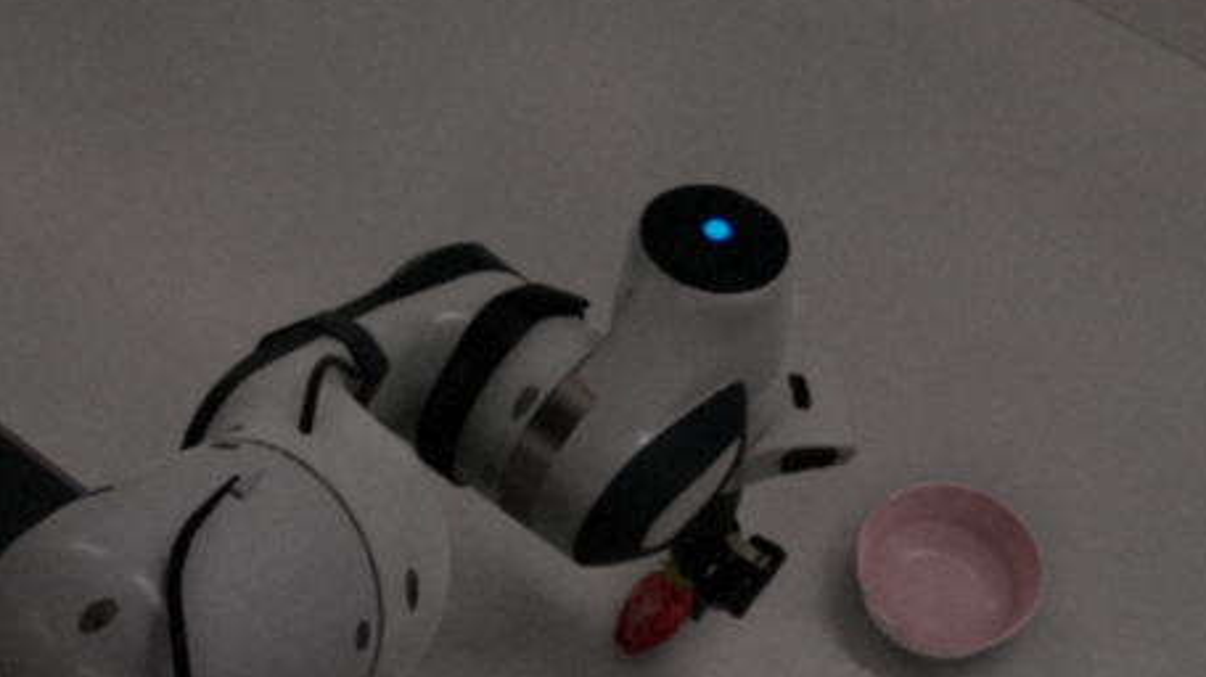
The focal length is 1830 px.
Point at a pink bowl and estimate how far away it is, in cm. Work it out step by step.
Position in the image: (953, 567)
Edge pixels: (907, 486), (988, 647)
Apparent size = √((988 − 907)² + (647 − 486)²) = 180 px
True size ≈ 12.0 cm
Depth = focal length × true size ÷ apparent size = 1830 × 12.0 ÷ 180 = 122.0 cm
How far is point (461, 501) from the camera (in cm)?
124.3
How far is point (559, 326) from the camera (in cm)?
84.3
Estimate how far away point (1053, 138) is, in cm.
137.4
